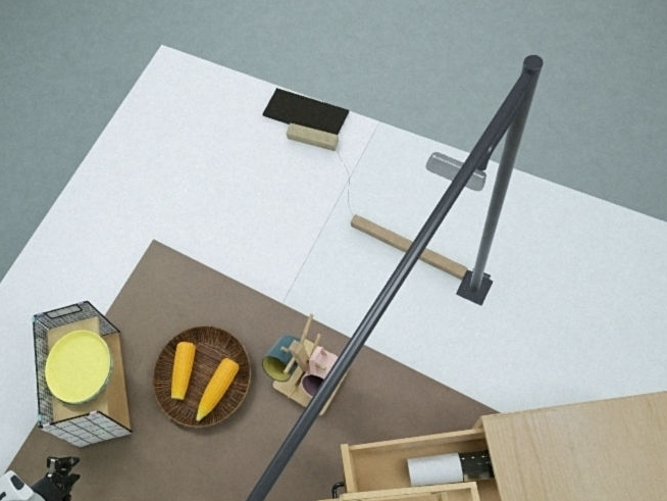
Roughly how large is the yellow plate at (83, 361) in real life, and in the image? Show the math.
True size ≈ 18.2 cm
Opposite edges: (77, 330), (77, 401)
Size in the image = 401 − 330 = 71 px
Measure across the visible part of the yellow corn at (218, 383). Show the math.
True size ≈ 18.3 cm
Opposite edges: (196, 421), (232, 361)
Size in the image = √((232 − 196)² + (421 − 361)²) = 70 px
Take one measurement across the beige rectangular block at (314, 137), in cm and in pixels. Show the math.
True size ≈ 16.5 cm
Opposite edges: (287, 130), (337, 143)
Size in the image = √((337 − 287)² + (143 − 130)²) = 52 px
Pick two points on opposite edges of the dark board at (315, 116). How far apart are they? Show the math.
True size ≈ 25.7 cm
Opposite edges: (269, 102), (342, 124)
Size in the image = √((342 − 269)² + (124 − 102)²) = 76 px
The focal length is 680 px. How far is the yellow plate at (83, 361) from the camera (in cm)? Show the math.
Depth = focal length × true size ÷ size in the image = 680 × 18.2 ÷ 71 = 174.3 cm
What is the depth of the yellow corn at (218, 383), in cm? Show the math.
Depth = focal length × true size ÷ size in the image = 680 × 18.3 ÷ 70 = 177.8 cm
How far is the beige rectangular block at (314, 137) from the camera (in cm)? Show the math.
Depth = focal length × true size ÷ size in the image = 680 × 16.5 ÷ 52 = 215.8 cm
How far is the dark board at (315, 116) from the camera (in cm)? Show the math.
Depth = focal length × true size ÷ size in the image = 680 × 25.7 ÷ 76 = 229.9 cm
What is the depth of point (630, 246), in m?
1.84
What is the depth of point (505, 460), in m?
1.38
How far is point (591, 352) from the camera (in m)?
1.75
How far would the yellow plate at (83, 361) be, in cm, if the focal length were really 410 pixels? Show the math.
Depth = focal length × true size ÷ size in the image = 410 × 18.2 ÷ 71 = 105.1 cm
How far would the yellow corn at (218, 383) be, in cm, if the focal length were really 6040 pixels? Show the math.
Depth = focal length × true size ÷ size in the image = 6040 × 18.3 ÷ 70 = 1579.0 cm
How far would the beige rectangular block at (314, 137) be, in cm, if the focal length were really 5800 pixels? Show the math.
Depth = focal length × true size ÷ size in the image = 5800 × 16.5 ÷ 52 = 1840.4 cm
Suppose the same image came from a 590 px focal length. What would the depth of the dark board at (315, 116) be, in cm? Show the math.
Depth = focal length × true size ÷ size in the image = 590 × 25.7 ÷ 76 = 199.5 cm
